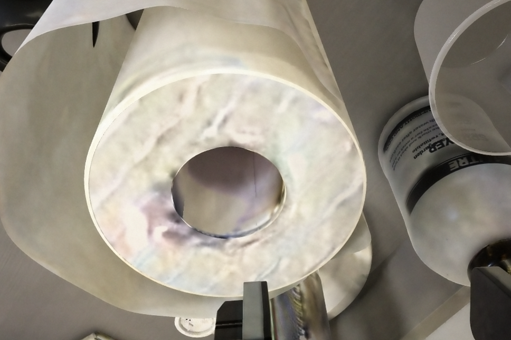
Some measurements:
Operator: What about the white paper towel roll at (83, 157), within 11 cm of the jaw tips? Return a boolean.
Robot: False
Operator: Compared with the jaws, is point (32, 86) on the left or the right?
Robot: Left.
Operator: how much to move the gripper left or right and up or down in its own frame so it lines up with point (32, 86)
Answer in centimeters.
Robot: 12.5 cm left, then 5.4 cm up.
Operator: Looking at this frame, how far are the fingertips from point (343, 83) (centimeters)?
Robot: 35.0 cm.
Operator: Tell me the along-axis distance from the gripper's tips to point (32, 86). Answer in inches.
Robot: 3.7 in.
